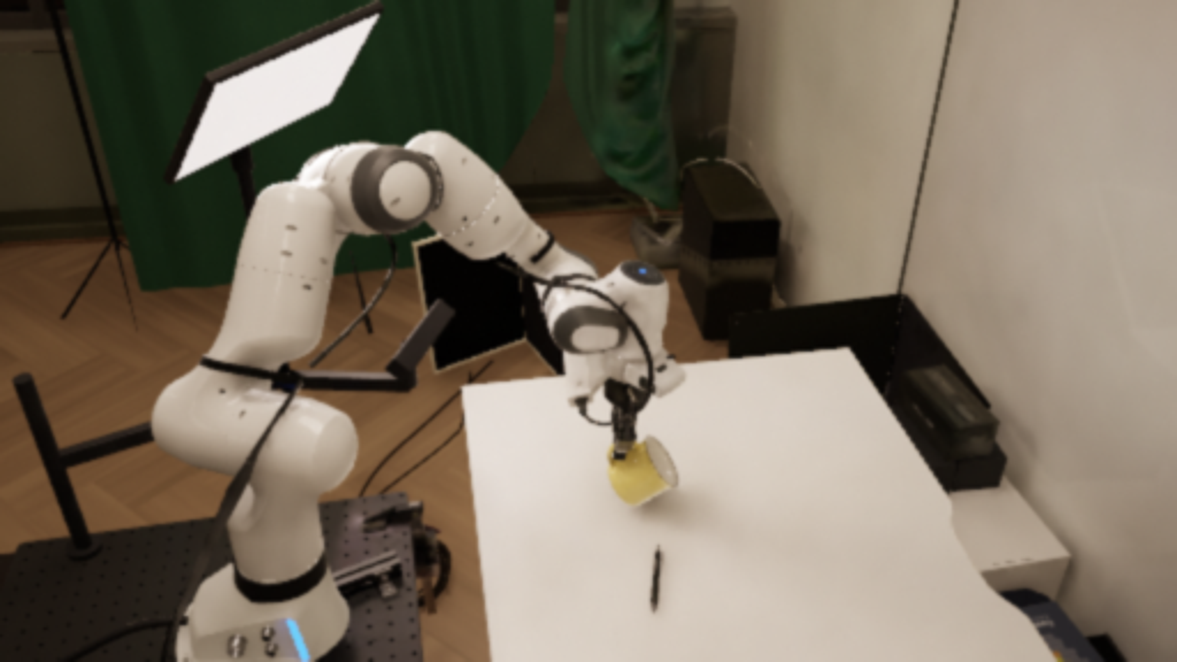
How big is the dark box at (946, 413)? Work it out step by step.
True size ≈ 22.6 cm
Endpoints: (905, 370), (985, 454)
Size in pixels = √((985 − 905)² + (454 − 370)²) = 116 px
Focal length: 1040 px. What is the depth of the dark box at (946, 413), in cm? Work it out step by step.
Distance from the camera = focal length × true size ÷ size in pixels = 1040 × 22.6 ÷ 116 = 202.6 cm
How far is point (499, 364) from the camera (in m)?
3.371
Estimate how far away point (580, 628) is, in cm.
154.3
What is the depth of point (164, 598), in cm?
153.0
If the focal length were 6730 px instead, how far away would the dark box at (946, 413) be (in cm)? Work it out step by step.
Distance from the camera = focal length × true size ÷ size in pixels = 6730 × 22.6 ÷ 116 = 1311.2 cm
